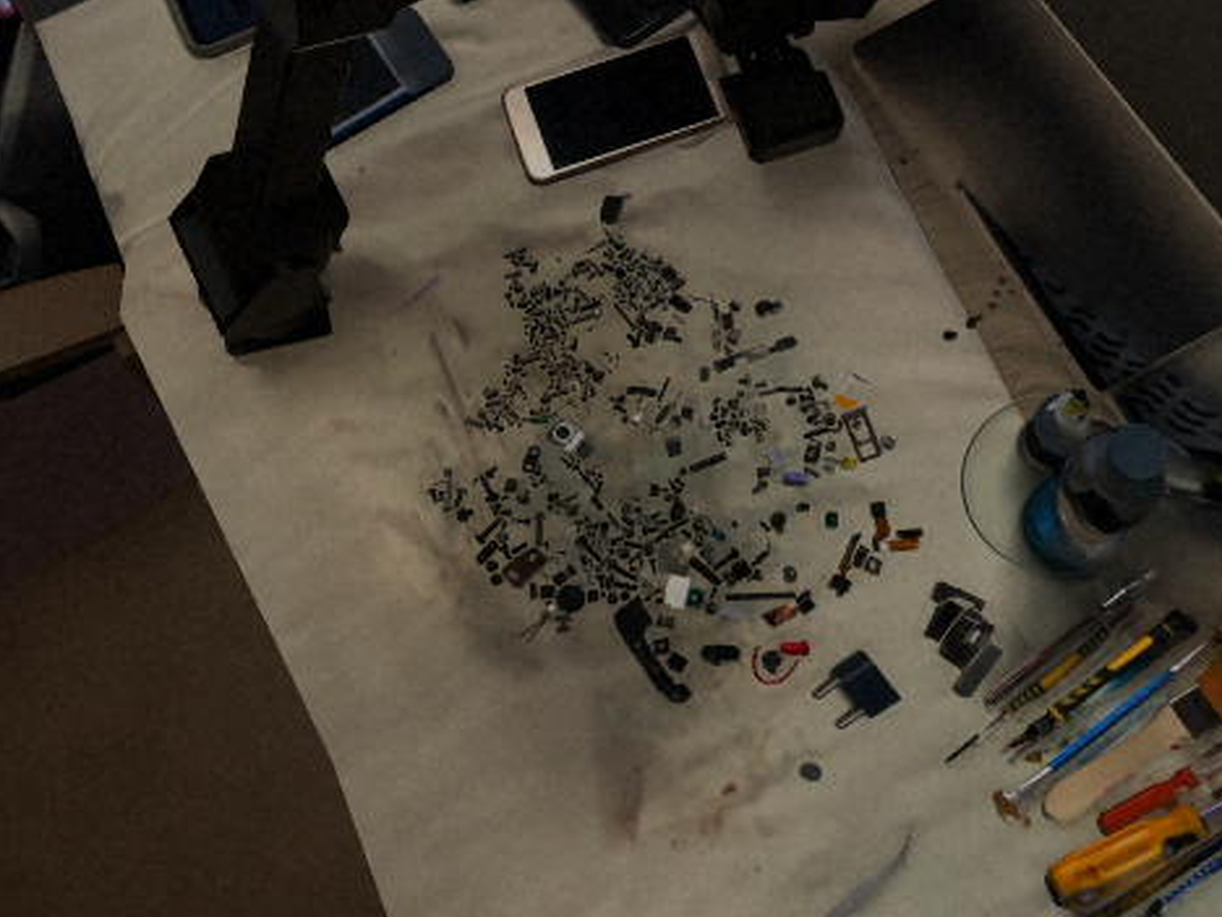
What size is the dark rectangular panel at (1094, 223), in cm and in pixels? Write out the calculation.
Actual size ≈ 28.8 cm
Endpoints: (934, 0), (1185, 348)
Apparent size = √((1185 - 934)² + (348 - 0)²) = 429 px
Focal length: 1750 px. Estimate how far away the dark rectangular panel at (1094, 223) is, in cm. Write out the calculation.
Distance = focal length · actual size / apparent size = 1750 · 28.8 / 429 = 117.5 cm
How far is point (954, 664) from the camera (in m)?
1.039
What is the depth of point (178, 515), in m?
1.358
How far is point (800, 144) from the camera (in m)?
1.070
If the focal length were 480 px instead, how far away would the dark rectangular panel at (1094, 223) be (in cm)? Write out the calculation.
Distance = focal length · actual size / apparent size = 480 · 28.8 / 429 = 32.2 cm
